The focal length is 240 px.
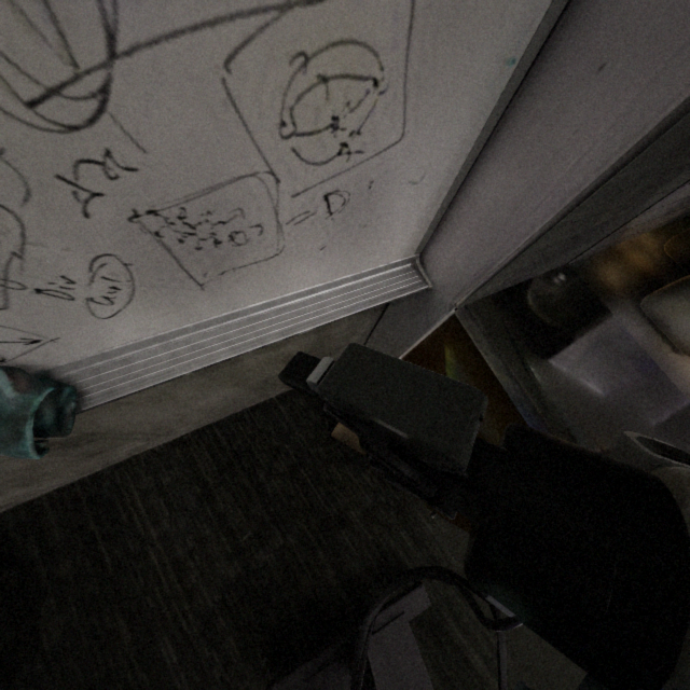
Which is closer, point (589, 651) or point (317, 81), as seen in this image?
point (589, 651)

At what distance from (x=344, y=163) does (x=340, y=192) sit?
0.105ft

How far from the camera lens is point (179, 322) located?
1.192 ft

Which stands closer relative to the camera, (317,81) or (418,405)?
(418,405)

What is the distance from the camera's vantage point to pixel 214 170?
20.8 cm

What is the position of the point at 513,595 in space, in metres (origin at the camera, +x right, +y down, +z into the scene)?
(0.059, 0.087, 0.084)

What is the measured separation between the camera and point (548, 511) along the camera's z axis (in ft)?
0.27

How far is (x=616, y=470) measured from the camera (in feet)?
0.29

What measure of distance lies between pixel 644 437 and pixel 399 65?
31.7 centimetres

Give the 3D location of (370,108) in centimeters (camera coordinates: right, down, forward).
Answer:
(2.3, -21.5, 21.8)

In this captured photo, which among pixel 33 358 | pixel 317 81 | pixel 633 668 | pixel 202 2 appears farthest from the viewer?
pixel 33 358

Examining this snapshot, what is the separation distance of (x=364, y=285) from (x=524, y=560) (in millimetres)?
443

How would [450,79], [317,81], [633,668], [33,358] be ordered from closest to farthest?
[633,668] < [317,81] < [450,79] < [33,358]

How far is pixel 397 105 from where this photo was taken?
0.739 ft

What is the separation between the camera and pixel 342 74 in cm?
18.8

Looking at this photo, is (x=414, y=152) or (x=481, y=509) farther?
(x=414, y=152)

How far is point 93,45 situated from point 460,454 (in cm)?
26.9

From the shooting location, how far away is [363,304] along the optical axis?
0.46 m

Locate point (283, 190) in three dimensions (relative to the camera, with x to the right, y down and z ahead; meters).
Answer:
(-0.065, -0.162, 0.250)

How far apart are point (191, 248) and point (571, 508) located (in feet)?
1.13

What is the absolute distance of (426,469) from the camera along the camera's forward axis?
0.11 m

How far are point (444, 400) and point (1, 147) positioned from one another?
29.2 centimetres

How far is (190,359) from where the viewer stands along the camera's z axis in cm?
38.1
